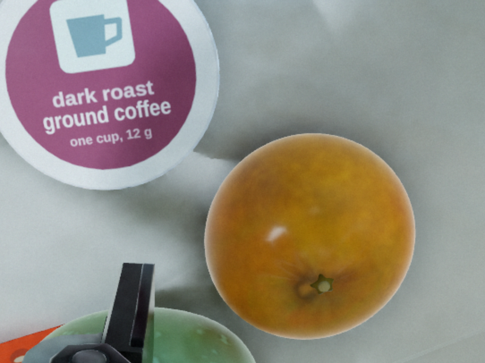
true width of the orange at (x=351, y=236): 5.2 centimetres
sensor-to-orange at (x=351, y=236) distance: 17.9 centimetres
